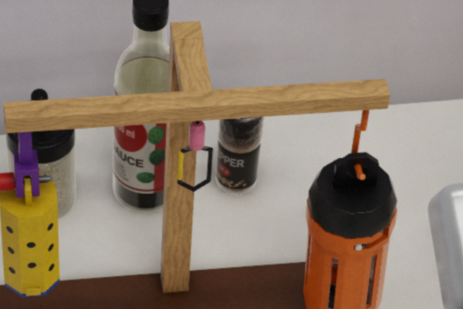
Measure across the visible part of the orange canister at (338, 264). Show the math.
Real size ≈ 7.0 cm
Edge pixels: (306, 261), (385, 269)
Size in the image = √((385 - 306)² + (269 - 261)²) = 79 px
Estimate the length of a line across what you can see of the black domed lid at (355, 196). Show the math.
Real size ≈ 7.3 cm
Edge pixels: (311, 216), (391, 181)
Size in the image = √((391 - 311)² + (216 - 181)²) = 87 px
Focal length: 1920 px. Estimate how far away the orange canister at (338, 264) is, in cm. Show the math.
Distance = focal length × real size / size in the image = 1920 × 7.0 / 79 = 170.1 cm
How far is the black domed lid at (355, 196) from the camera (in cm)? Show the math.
Distance = focal length × real size / size in the image = 1920 × 7.3 / 87 = 161.1 cm
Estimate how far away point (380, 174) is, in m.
1.608
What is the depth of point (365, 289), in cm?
166.0
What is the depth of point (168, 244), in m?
1.723
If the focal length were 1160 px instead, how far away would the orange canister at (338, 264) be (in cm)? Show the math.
Distance = focal length × real size / size in the image = 1160 × 7.0 / 79 = 102.8 cm
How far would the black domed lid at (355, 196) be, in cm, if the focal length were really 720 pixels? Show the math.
Distance = focal length × real size / size in the image = 720 × 7.3 / 87 = 60.4 cm
